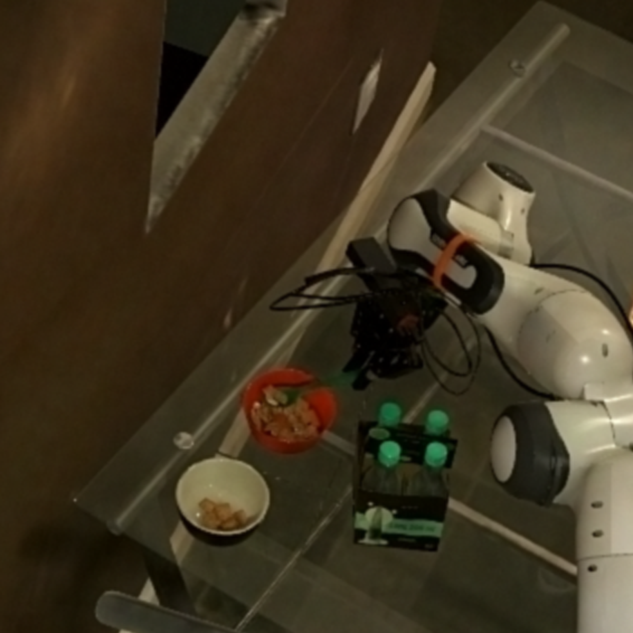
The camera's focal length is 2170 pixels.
Input: Find the real distance, not the image one, between the spot at (615, 556) and the spot at (462, 208). Answer in m.
Output: 0.57
Input: Find the real distance, not the image one, between the spot at (599, 574) and the spot at (413, 492). Answer in m.
Output: 0.54
Input: Find the real distance, not the image one, between the spot at (406, 539) and the spot at (481, 185). Answer in m.
Output: 0.45
Input: I need to know which is nearer the camera, the spot at (406, 539) or the spot at (599, 574).
Output: spot at (599, 574)
Input: Camera-to-spot at (413, 492) range in m?
Output: 2.64
Input: From the camera, how far is the spot at (462, 208) in m?
Output: 2.55
